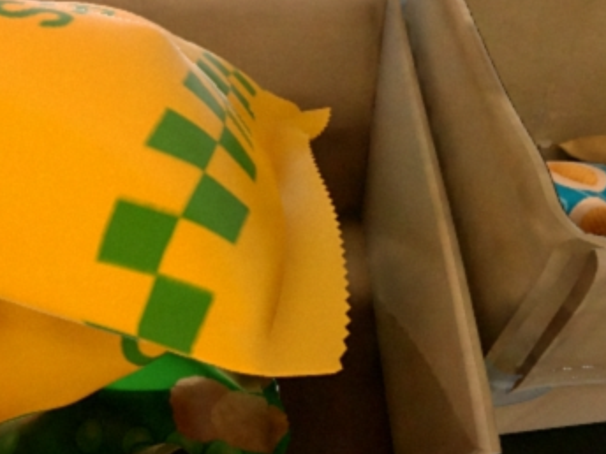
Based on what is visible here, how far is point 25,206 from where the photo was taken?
7.1cm

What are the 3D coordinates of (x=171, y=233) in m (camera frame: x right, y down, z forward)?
(-0.018, 0.002, 0.070)

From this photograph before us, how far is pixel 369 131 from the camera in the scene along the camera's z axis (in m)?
0.279

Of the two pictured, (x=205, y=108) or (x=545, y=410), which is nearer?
(x=205, y=108)

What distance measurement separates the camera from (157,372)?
161mm

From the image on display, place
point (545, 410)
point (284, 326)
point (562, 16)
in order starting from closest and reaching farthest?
1. point (284, 326)
2. point (545, 410)
3. point (562, 16)

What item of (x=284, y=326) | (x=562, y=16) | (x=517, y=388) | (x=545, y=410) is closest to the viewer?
(x=284, y=326)

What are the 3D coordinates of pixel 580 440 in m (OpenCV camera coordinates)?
(0.155, 0.119, 0.217)

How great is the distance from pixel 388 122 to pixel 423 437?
0.466 feet

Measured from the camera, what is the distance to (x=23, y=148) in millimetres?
71

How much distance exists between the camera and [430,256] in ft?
0.470

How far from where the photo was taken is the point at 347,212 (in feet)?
1.087

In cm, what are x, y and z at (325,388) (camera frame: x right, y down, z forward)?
(1.4, 9.1, 24.7)

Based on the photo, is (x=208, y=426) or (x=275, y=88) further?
(x=275, y=88)

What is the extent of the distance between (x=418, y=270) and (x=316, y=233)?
81mm

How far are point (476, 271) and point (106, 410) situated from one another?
0.431ft

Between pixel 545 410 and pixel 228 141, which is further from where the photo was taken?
pixel 545 410

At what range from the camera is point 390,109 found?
0.215 m

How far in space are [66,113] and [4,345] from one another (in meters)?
0.055

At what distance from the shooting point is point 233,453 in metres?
0.146

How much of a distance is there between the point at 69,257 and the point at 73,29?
0.038m

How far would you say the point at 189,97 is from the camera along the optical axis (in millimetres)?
86
